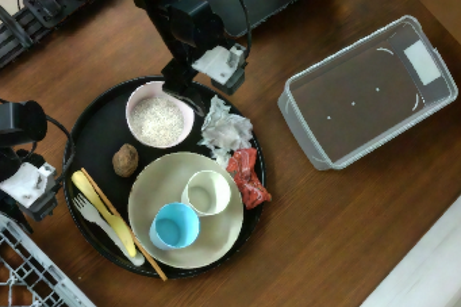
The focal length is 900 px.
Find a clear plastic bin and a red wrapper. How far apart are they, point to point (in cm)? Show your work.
Clear plastic bin: at (327, 123), depth: about 171.3 cm
Red wrapper: at (242, 173), depth: about 161.1 cm
Gap in the image plane: about 18.5 cm
Depth gap = 171.3 - 161.1 = 10.2 cm
Total distance = sqrt(gap in the image plane^2 + depth gap^2) = sqrt(18.5^2 + 10.2^2) = 21.1 cm
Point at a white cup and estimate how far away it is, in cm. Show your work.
Location: (211, 191)
Opposite edges: (193, 210), (222, 175)
Size in the image = sqrt((222 - 193)^2 + (210 - 175)^2) = 45 px
Physical size: about 8.0 cm
Distance from the camera = focal length * physical size / size in the image = 900 * 8.0 / 45 = 160.0 cm
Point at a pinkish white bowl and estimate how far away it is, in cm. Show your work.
Location: (153, 89)
Opposite edges: (132, 94), (182, 140)
Size in the image = sqrt((182 - 132)^2 + (140 - 94)^2) = 68 px
Physical size: about 11.8 cm
Distance from the camera = focal length * physical size / size in the image = 900 * 11.8 / 68 = 156.2 cm
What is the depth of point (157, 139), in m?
1.57
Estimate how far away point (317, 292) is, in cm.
164.0
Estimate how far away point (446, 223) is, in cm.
168.8
